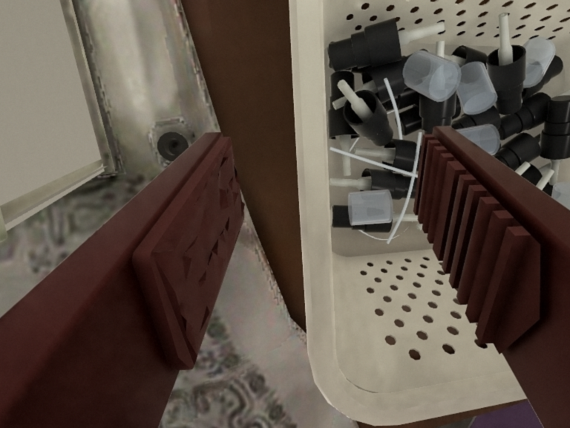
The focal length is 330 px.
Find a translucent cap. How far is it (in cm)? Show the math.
Pixel: (473, 77)
Opposite edges: (464, 64), (483, 111)
Apparent size = √((483 - 464)² + (111 - 64)²) = 51 px
True size ≈ 2.6 cm
Distance from the camera = focal length · true size / apparent size = 330 · 2.6 / 51 = 16.8 cm
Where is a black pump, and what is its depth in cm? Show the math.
Pixel: (388, 39)
Opposite edges: (329, 59), (443, 25)
Apparent size = √((443 - 329)² + (59 - 25)²) = 119 px
True size ≈ 5.2 cm
Distance from the camera = focal length · true size / apparent size = 330 · 5.2 / 119 = 14.4 cm
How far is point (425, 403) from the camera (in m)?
0.094
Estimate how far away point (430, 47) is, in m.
0.185
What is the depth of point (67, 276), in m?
0.034
